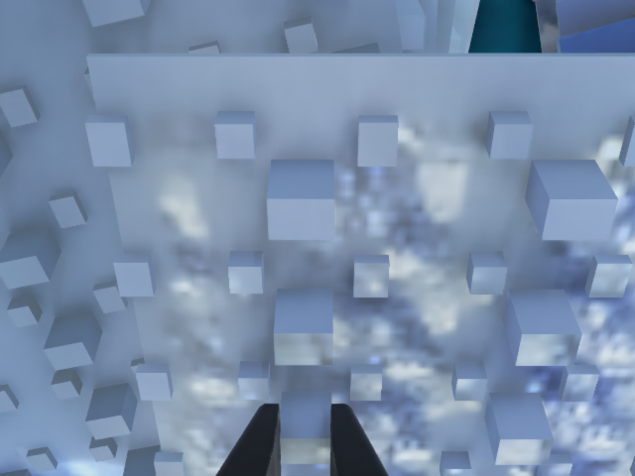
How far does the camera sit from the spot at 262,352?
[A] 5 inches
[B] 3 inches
A
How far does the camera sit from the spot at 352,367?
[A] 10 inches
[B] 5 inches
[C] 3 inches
B
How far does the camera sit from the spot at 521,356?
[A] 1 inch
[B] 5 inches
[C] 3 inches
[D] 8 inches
B
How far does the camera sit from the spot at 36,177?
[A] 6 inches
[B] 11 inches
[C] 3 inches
A
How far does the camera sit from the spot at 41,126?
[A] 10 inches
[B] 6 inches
B
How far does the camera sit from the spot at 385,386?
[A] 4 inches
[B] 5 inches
B
